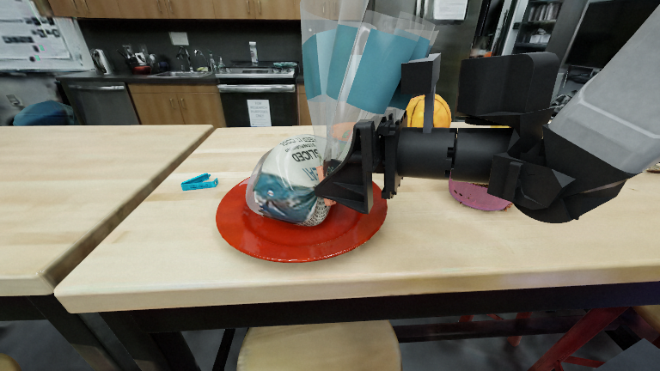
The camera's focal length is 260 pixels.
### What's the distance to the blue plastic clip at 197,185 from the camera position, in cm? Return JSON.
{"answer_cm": 47.9}

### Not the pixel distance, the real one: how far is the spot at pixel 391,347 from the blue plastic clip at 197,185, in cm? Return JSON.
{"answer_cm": 50.8}

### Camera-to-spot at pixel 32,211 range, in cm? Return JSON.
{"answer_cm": 42.4}

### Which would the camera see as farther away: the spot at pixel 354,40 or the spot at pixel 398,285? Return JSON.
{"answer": "spot at pixel 398,285"}

